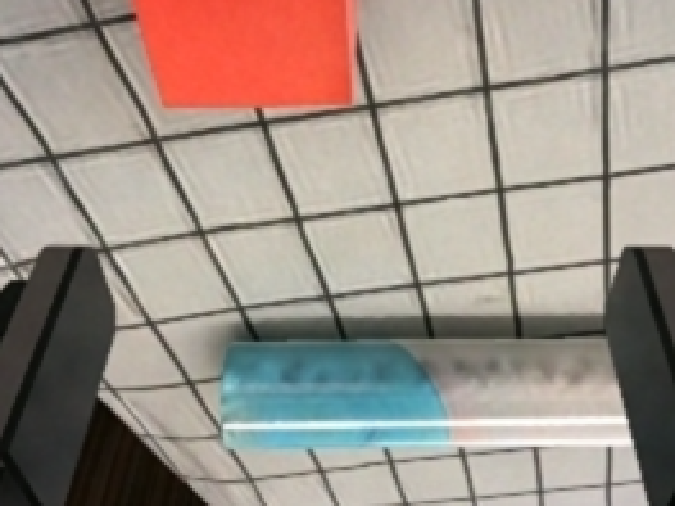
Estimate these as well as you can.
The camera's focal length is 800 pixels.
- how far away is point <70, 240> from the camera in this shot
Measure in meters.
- 0.313 m
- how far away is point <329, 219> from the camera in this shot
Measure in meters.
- 0.303 m
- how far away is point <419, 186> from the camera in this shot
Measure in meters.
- 0.289 m
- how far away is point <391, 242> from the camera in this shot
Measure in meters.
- 0.312 m
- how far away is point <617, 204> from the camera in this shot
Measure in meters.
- 0.292 m
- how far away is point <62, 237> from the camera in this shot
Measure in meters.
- 0.312 m
